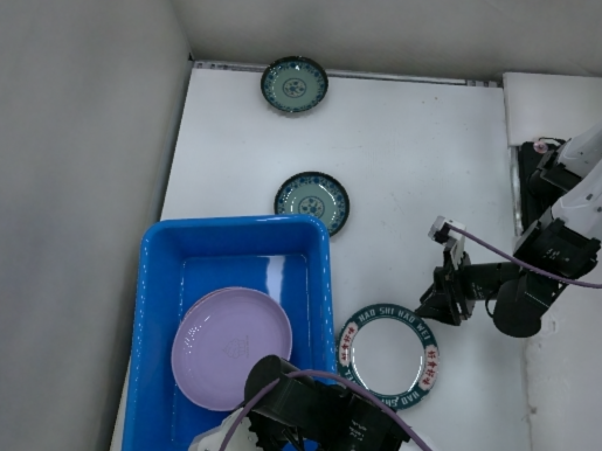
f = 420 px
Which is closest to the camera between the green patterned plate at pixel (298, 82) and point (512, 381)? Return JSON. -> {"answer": "point (512, 381)"}
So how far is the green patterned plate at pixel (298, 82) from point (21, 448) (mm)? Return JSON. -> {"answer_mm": 812}
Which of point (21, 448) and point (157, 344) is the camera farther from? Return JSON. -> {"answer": "point (157, 344)"}
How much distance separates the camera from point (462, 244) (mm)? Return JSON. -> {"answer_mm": 649}
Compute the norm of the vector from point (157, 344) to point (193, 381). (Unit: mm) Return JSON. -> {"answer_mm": 86}
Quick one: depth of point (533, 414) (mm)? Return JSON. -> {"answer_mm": 710}
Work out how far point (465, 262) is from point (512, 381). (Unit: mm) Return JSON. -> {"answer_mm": 255}
